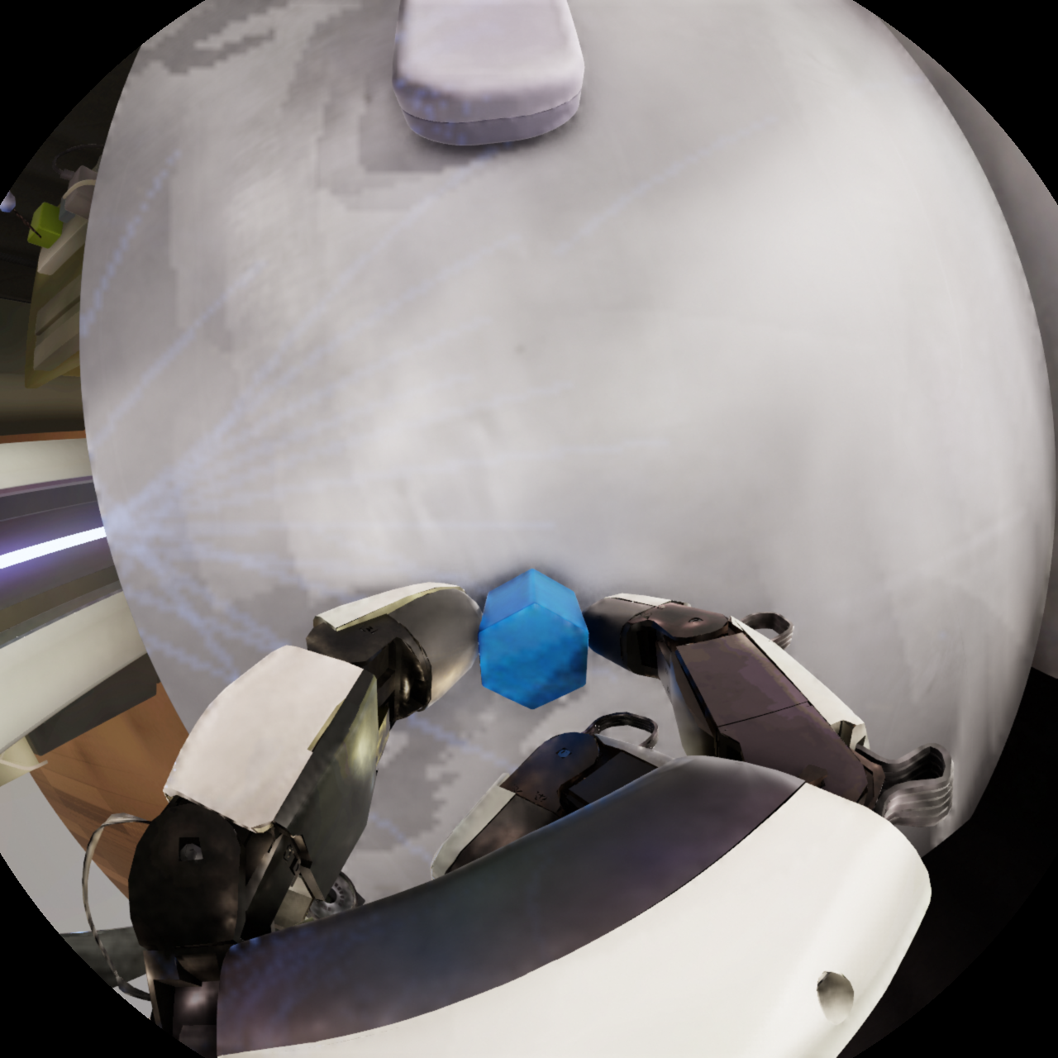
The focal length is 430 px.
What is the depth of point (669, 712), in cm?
15.7
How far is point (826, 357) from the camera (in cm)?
13.0
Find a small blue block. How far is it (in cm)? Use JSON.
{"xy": [515, 659], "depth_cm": 11.2}
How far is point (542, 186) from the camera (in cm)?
11.9
